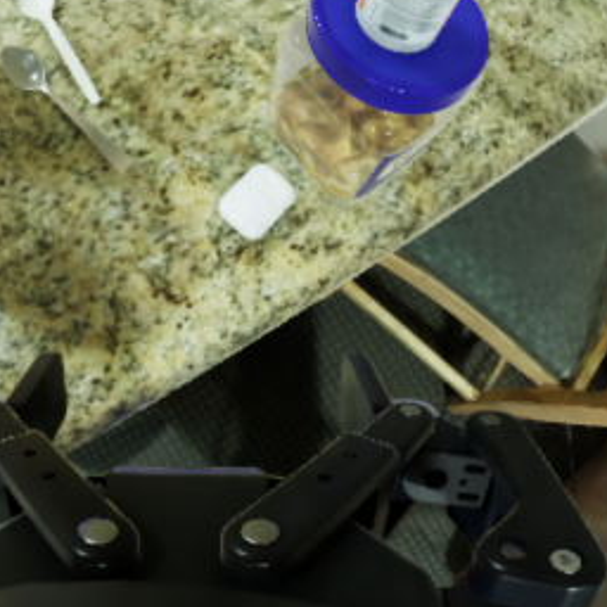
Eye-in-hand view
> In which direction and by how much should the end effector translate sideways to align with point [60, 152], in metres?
left 0.134
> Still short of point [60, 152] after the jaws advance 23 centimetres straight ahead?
yes
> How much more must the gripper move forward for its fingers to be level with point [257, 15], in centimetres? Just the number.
36.9
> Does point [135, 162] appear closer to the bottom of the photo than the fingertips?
no
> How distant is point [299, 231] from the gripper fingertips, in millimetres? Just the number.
283
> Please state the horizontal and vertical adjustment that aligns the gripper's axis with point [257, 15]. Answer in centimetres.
right 3.9, then up 18.0
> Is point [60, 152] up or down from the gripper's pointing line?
up
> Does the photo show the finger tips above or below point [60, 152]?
below
